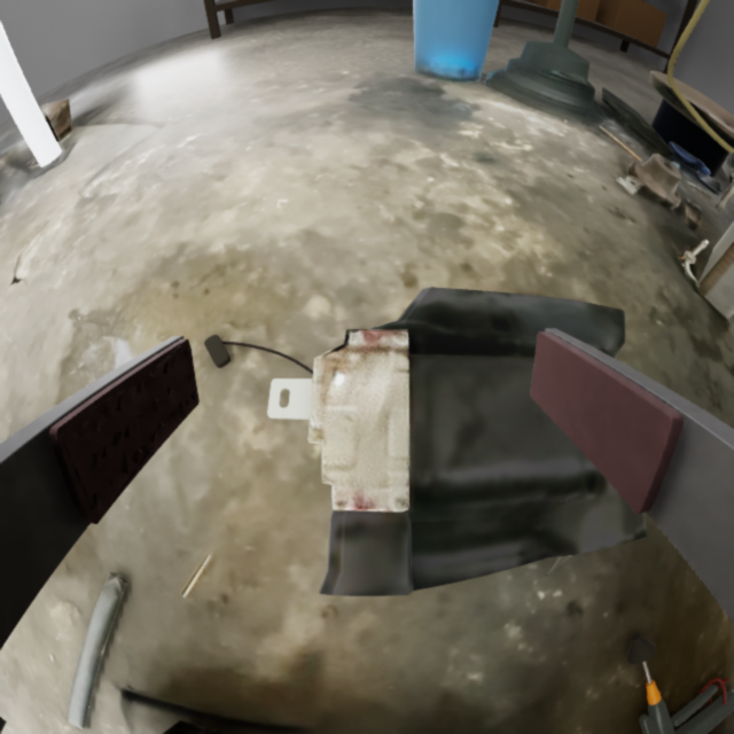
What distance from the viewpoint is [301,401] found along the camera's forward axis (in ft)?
0.754

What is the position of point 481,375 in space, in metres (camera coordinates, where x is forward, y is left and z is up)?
(0.230, -0.073, -0.005)

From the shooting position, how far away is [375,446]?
20.6 centimetres

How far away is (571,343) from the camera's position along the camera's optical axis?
81 mm

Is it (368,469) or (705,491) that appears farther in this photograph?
(368,469)

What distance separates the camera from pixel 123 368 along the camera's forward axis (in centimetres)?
6.8

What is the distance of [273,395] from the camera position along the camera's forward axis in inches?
9.13

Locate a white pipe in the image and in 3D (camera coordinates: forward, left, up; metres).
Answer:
(29, 130), at (0.545, 0.892, 0.626)

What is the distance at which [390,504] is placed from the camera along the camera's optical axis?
192 millimetres

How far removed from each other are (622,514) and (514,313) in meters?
0.165

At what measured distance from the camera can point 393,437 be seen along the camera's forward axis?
0.208m

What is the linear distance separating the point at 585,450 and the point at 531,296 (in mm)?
236

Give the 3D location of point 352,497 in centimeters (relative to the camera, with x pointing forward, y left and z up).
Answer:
(19.4, 0.8, -7.1)

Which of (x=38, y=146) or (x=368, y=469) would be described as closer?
(x=368, y=469)

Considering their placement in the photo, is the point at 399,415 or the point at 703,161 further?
the point at 703,161

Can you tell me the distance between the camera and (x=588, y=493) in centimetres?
19.8

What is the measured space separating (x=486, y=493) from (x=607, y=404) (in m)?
0.158

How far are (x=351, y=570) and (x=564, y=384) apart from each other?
0.154m
